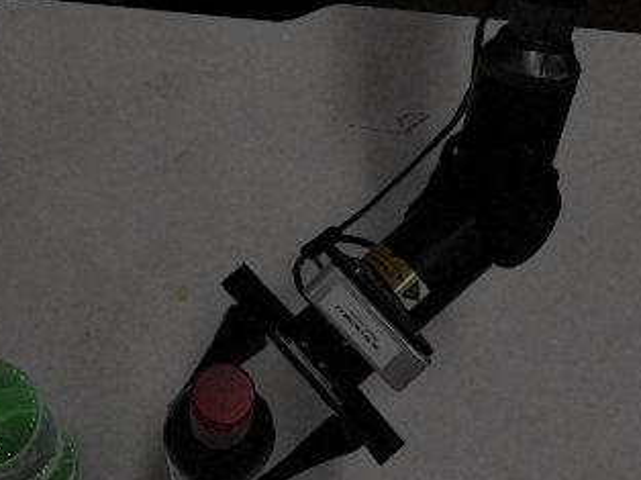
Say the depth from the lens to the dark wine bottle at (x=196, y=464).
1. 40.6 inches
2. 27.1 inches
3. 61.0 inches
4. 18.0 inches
4. 18.0 inches
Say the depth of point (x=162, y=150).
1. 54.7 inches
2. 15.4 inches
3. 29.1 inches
3. 29.1 inches
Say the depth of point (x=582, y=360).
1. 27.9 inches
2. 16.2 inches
1. 27.9 inches
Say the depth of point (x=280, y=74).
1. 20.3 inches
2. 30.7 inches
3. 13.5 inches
2. 30.7 inches
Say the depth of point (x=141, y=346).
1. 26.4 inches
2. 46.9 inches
1. 26.4 inches
